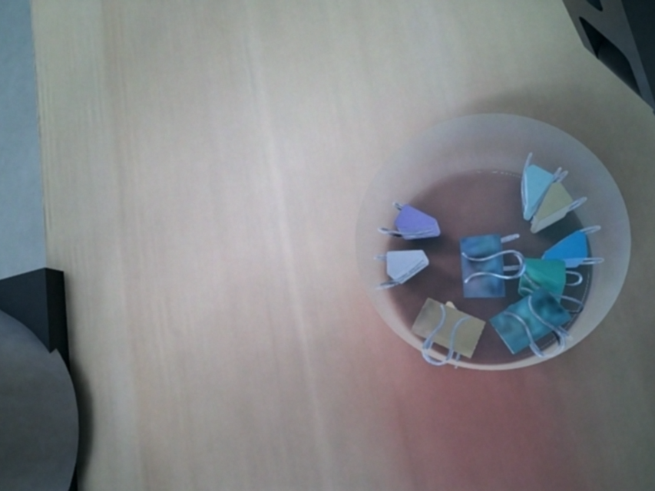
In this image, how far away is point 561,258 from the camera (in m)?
0.23

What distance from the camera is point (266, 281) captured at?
0.937 feet

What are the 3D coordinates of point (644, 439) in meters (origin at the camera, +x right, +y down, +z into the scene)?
(0.129, 0.079, 0.229)

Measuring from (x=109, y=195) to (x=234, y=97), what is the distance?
9.4 cm

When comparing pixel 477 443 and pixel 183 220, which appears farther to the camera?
pixel 183 220

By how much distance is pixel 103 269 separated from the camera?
31.4 cm

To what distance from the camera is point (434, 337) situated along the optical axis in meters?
0.22

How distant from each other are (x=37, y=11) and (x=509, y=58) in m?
0.31

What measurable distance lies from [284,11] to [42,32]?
17.2 centimetres

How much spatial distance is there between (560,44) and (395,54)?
0.08 metres

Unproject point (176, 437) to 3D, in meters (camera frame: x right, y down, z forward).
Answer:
(-0.078, 0.099, 0.282)

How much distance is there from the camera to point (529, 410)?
0.24 m

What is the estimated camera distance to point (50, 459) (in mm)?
272

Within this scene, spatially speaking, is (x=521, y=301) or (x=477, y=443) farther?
(x=477, y=443)

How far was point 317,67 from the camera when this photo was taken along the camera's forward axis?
0.30 meters

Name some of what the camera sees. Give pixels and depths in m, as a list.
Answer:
- binder clip (571, 255): 0.224 m

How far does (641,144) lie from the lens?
0.25 m

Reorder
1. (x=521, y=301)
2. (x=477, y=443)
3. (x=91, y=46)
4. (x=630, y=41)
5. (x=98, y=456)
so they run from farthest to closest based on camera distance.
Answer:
(x=91, y=46)
(x=98, y=456)
(x=477, y=443)
(x=521, y=301)
(x=630, y=41)
